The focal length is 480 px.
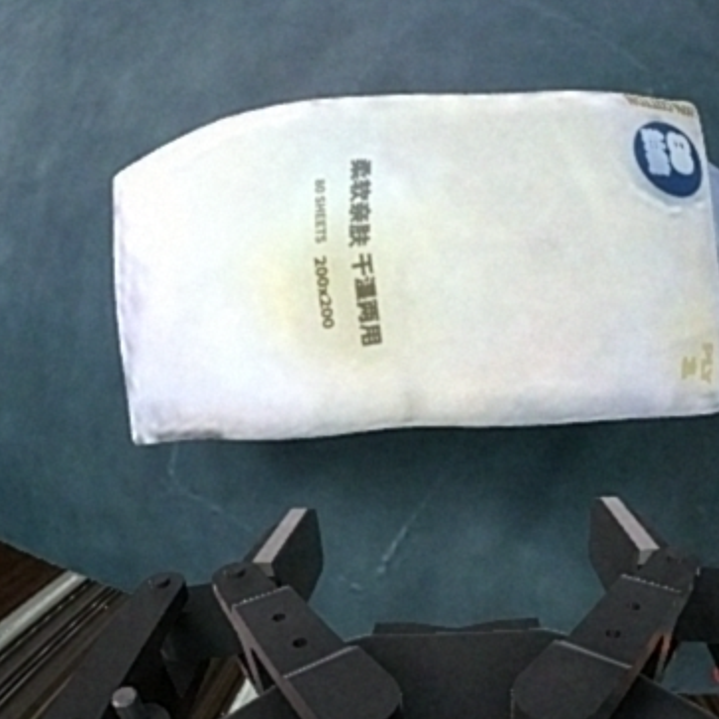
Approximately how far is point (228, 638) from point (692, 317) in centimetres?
16.0

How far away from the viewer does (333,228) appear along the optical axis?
143 mm

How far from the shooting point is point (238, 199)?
15.4 cm

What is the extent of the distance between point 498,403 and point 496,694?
0.313 feet

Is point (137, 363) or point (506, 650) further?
point (137, 363)

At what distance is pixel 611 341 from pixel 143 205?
0.175 metres

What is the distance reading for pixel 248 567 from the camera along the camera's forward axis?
0.102 meters

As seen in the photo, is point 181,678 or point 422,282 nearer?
point 181,678

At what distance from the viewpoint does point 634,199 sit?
0.124 meters

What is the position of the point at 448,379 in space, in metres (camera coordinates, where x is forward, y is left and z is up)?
(0.140, -0.026, -0.006)

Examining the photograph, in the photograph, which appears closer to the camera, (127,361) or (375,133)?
(375,133)

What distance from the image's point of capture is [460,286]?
0.446ft

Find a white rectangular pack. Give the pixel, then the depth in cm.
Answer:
[298, 325], 15.0 cm

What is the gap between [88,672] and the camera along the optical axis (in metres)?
0.065

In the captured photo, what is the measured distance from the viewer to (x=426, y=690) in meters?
0.058

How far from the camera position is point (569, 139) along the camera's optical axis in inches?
5.01

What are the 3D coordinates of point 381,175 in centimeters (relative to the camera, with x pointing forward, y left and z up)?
(13.9, -0.5, 5.6)

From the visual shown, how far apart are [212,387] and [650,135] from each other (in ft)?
0.554
